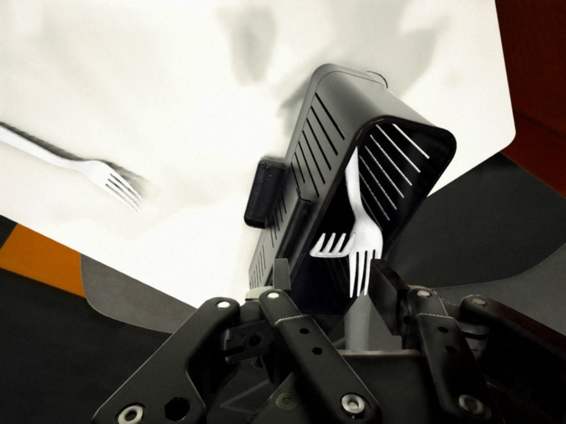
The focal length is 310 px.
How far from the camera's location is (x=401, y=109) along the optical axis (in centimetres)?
17.8

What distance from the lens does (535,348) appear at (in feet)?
0.310

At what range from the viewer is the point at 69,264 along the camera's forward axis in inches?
48.94

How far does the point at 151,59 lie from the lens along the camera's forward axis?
0.224m

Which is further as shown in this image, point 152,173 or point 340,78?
point 152,173

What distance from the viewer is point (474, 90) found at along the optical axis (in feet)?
0.870

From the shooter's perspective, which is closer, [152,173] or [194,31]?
[194,31]

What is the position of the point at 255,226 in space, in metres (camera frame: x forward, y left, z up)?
(0.317, 0.029, -0.015)

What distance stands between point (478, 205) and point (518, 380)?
0.675 m

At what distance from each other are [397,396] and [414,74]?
9.74 inches

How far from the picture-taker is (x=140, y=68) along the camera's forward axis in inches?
8.93

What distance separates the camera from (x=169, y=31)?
214 mm

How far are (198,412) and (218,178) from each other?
0.240 metres

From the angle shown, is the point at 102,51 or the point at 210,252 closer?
the point at 102,51

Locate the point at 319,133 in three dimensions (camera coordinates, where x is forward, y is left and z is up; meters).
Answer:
(0.206, -0.024, 0.052)

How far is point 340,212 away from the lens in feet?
0.813

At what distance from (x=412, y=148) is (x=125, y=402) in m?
0.195

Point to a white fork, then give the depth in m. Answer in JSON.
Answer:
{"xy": [336, 253], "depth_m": 0.197}
